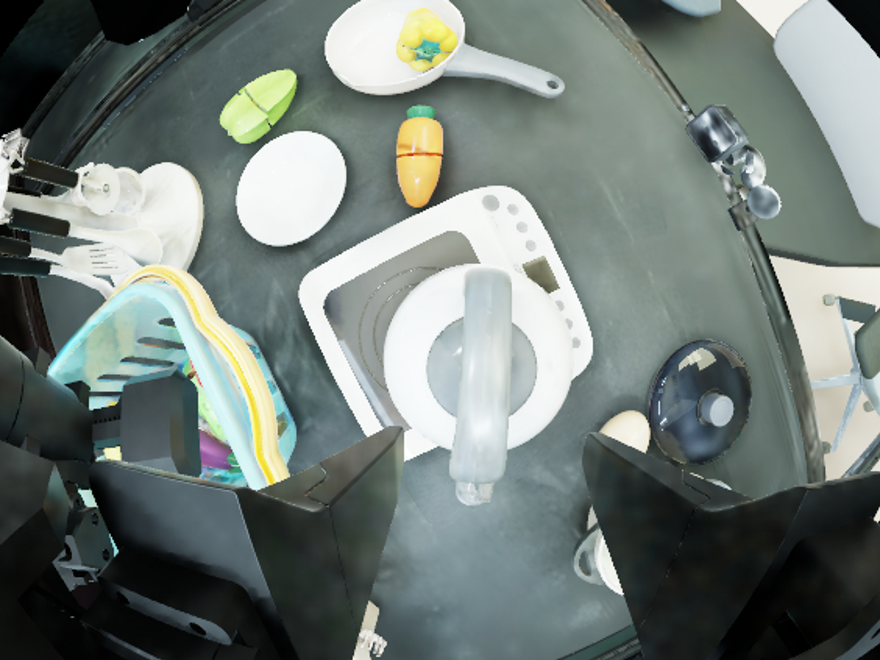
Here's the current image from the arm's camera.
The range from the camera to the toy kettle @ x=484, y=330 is 15cm.
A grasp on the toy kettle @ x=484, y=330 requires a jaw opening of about 11cm.
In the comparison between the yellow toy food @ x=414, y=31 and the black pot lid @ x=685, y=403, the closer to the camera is the yellow toy food.
